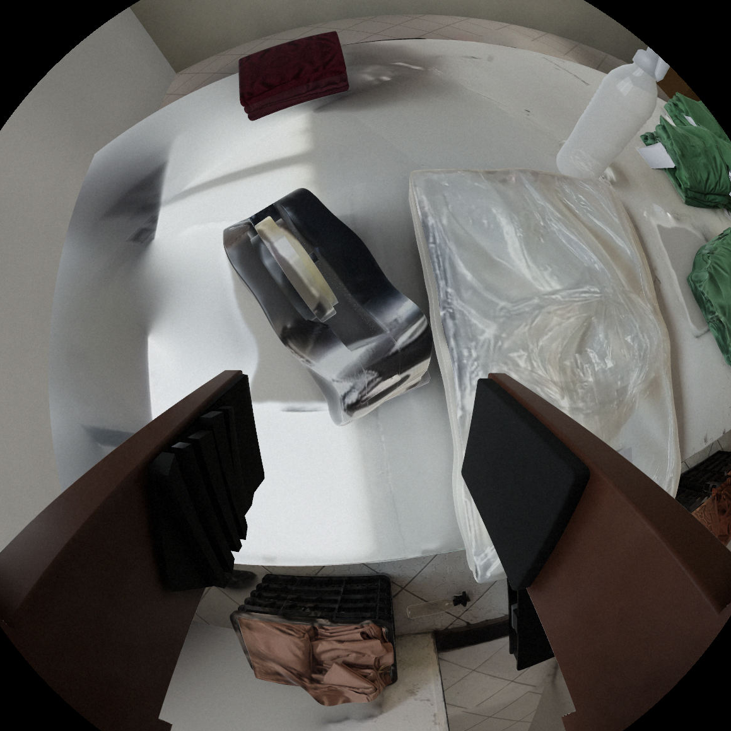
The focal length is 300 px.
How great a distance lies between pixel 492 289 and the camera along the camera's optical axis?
0.215 m

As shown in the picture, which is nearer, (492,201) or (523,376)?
(523,376)

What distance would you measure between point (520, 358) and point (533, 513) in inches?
7.64

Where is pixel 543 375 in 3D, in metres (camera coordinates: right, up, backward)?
(0.133, -0.006, -0.199)

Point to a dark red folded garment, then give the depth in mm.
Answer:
(321,50), 261 mm

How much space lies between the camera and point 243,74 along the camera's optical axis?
27.2 centimetres

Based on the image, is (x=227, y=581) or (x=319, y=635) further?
(x=319, y=635)

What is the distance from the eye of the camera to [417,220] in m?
0.236

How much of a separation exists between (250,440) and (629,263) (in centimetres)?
33.9

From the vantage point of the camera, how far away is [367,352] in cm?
20.3

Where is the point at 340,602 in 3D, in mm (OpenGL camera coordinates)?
(-86, -818, -821)

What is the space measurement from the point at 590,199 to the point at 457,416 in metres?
0.272

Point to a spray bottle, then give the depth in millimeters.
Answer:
(584, 147), 206 millimeters

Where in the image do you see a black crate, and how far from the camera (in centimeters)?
(271, 603), 80.3 centimeters

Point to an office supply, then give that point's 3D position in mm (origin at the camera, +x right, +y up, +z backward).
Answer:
(280, 260), at (-49, 61, -163)

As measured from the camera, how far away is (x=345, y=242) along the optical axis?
0.190 meters

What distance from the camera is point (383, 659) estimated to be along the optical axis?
0.606 m

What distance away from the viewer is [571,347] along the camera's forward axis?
0.674 feet

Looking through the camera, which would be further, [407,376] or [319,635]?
[319,635]

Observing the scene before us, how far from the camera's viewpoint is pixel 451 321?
216 mm

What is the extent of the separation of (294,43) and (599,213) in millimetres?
494
